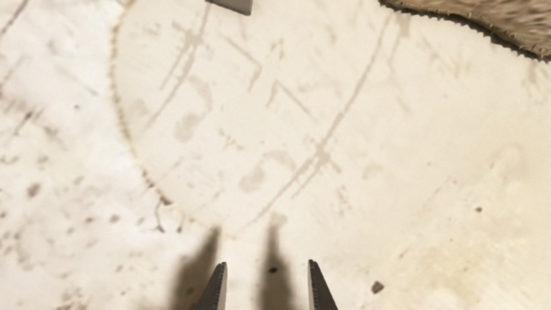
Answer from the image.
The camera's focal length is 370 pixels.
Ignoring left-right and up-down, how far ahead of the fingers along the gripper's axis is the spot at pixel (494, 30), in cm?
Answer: Approx. 9.4 cm.
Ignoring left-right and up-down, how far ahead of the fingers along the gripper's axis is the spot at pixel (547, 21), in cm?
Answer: Approx. 8.3 cm.
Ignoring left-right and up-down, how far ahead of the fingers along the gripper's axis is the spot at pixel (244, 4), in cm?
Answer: Approx. 9.8 cm.
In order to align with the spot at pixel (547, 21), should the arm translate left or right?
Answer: Right.
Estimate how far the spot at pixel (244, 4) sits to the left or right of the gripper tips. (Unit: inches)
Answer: Left 0.4 in.
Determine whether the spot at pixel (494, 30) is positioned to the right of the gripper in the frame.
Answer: Yes.
